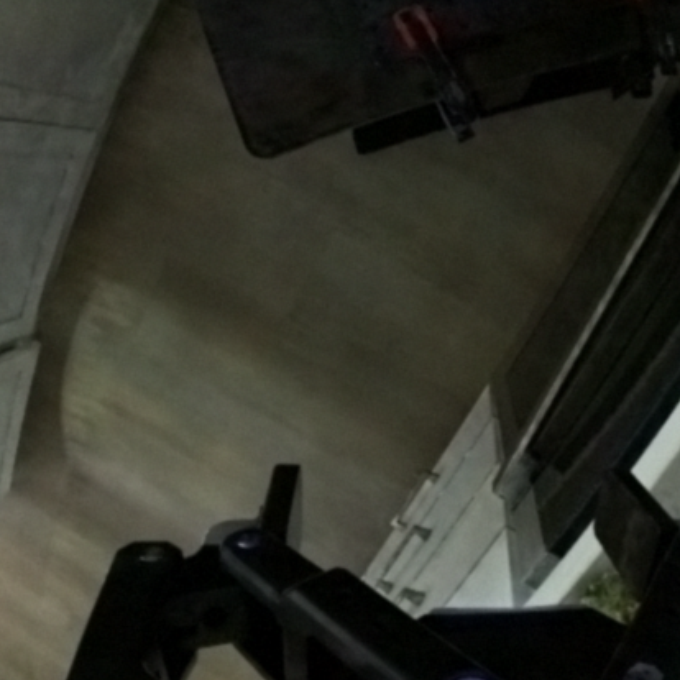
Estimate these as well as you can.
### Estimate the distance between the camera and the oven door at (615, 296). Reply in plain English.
The oven door at (615, 296) sits about 54.9 centimetres away.

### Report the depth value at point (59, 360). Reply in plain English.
I'd say 151.6 centimetres.

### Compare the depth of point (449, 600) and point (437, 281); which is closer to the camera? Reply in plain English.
The closer one is point (449, 600).

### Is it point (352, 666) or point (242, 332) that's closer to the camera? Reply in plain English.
I'd say point (352, 666).

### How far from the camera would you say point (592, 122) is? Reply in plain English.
It's about 114.6 centimetres away.

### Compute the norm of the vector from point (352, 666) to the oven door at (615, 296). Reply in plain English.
About 55.0 centimetres.

